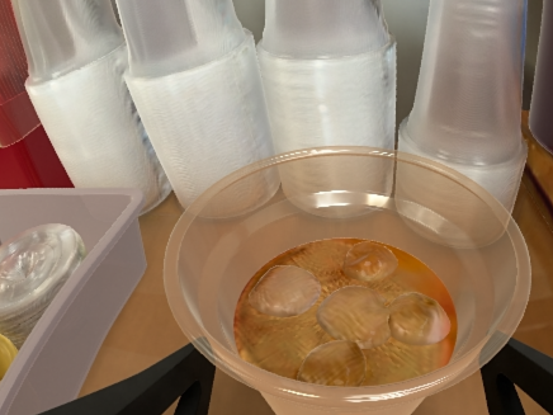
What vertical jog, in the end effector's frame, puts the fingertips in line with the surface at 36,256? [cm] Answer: down by 1.3
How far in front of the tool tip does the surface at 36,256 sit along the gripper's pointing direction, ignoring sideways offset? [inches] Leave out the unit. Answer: 2.8
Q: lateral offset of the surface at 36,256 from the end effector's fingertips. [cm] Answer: left by 19.9
